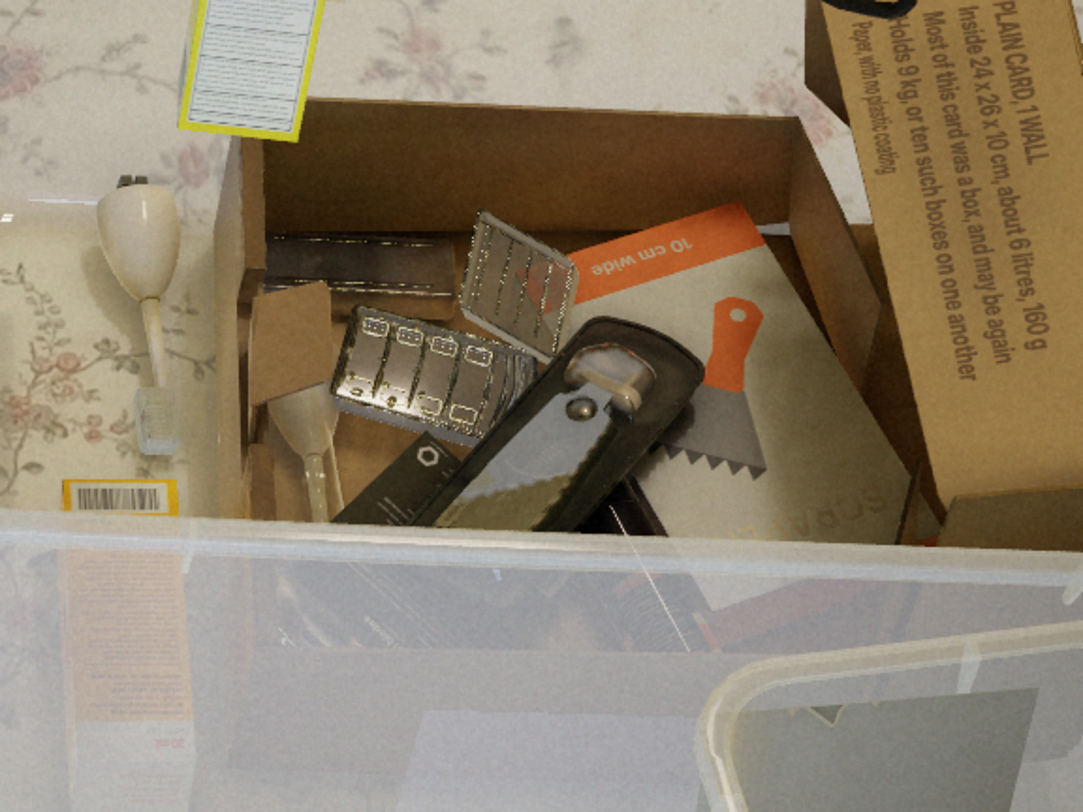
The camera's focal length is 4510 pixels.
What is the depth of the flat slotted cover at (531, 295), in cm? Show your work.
Real size ~ 5.3 cm
Endpoints: (466, 259), (571, 318)
Apparent size = sqrt((571 - 466)**2 + (318 - 259)**2) = 120 px
Depth = focal length * real size / apparent size = 4510 * 5.3 / 120 = 199.2 cm
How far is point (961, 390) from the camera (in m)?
1.70
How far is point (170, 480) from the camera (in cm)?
185.8
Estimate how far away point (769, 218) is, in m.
2.02
